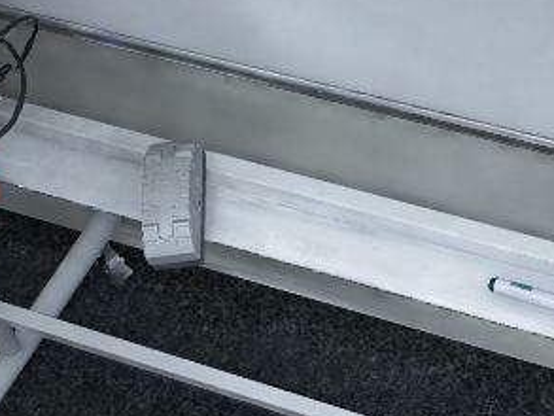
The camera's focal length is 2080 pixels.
* **the eraser end-to-end length:** 0.14 m.
* **the eraser aperture needed:** 0.07 m.
* **estimated depth of the eraser:** 2.15 m.
